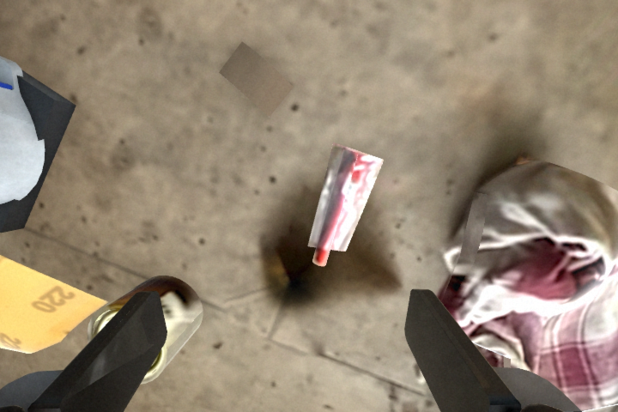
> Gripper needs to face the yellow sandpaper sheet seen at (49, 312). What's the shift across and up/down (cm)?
left 27.6cm, down 13.9cm
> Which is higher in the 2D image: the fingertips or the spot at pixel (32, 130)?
the spot at pixel (32, 130)
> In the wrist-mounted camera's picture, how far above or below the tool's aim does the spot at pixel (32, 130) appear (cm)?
up 5.6cm
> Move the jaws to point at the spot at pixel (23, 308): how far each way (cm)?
left 29.2cm, down 12.7cm
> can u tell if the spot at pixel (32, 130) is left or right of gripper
left
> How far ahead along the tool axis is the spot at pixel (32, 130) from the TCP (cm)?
about 18.9cm
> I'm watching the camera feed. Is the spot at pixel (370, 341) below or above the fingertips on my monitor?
below
